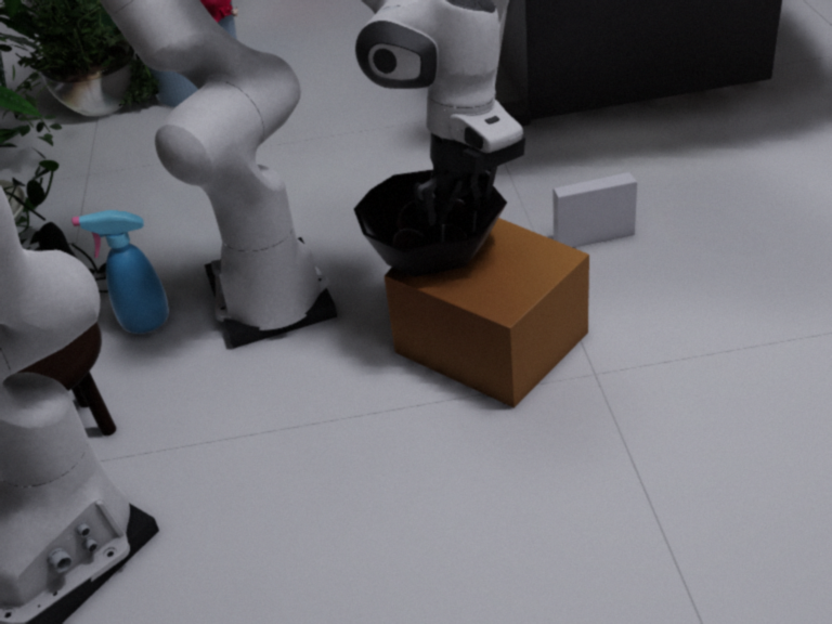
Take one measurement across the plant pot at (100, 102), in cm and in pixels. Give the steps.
Actual size ≈ 16.7 cm
Opposite edges: (57, 99), (132, 70)
Size in pixels = √((132 - 57)² + (99 - 70)²) = 80 px
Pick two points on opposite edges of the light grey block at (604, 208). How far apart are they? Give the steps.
Actual size ≈ 13.6 cm
Opposite edges: (553, 219), (635, 202)
Size in pixels = √((635 - 553)² + (219 - 202)²) = 84 px
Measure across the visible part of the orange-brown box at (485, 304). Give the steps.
Actual size ≈ 24.6 cm
Opposite edges: (451, 378), (522, 227)
Size in pixels = √((522 - 451)² + (378 - 227)²) = 167 px
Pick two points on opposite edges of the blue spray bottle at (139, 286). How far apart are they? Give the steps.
Actual size ≈ 8.2 cm
Opposite edges: (109, 297), (160, 280)
Size in pixels = √((160 - 109)² + (297 - 280)²) = 54 px
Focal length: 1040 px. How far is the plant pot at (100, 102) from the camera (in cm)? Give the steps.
Distance = focal length × actual size / size in pixels = 1040 × 16.7 / 80 = 217.1 cm
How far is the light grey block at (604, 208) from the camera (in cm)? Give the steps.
Distance = focal length × actual size / size in pixels = 1040 × 13.6 / 84 = 168.4 cm
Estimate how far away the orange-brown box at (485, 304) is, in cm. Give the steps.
Distance = focal length × actual size / size in pixels = 1040 × 24.6 / 167 = 153.2 cm
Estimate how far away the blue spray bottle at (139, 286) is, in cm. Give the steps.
Distance = focal length × actual size / size in pixels = 1040 × 8.2 / 54 = 157.9 cm
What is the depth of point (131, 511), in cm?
134.6
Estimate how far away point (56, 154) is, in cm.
214.7
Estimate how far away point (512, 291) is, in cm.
142.3
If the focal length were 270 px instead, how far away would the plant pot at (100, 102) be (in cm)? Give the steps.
Distance = focal length × actual size / size in pixels = 270 × 16.7 / 80 = 56.4 cm
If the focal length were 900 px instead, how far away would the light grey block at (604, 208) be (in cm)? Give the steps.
Distance = focal length × actual size / size in pixels = 900 × 13.6 / 84 = 145.7 cm
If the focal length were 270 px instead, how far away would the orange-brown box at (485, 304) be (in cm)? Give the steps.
Distance = focal length × actual size / size in pixels = 270 × 24.6 / 167 = 39.8 cm
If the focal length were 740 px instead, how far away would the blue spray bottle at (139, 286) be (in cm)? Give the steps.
Distance = focal length × actual size / size in pixels = 740 × 8.2 / 54 = 112.4 cm
